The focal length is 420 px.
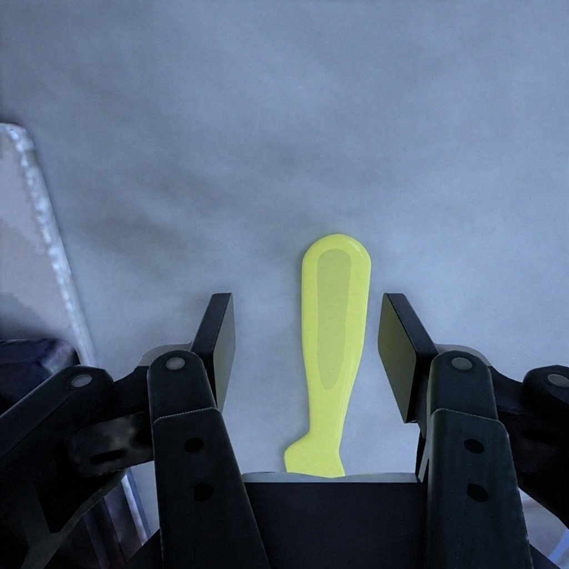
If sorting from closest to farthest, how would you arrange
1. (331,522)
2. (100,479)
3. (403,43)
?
(331,522) → (100,479) → (403,43)

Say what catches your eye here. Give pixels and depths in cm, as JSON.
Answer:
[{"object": "yellow utensil", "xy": [326, 268], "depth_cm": 13.7}]

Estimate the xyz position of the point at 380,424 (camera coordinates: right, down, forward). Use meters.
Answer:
(0.041, 0.059, 0.177)

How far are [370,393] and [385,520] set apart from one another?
0.362ft

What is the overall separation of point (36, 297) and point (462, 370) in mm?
136

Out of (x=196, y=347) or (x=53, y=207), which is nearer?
(x=196, y=347)

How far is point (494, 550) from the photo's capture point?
50mm

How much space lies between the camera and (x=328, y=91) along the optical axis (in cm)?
11.8

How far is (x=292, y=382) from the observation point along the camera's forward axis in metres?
0.168

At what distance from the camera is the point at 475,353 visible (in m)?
0.106

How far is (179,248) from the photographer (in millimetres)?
142

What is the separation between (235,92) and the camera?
119mm

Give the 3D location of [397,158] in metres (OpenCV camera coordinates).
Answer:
(0.034, -0.038, 0.126)

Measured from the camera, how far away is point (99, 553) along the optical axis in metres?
0.183

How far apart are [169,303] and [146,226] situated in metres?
0.029

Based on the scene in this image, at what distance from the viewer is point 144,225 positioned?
13.8cm

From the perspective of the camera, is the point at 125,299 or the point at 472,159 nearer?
the point at 472,159

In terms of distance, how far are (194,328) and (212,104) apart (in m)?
0.078
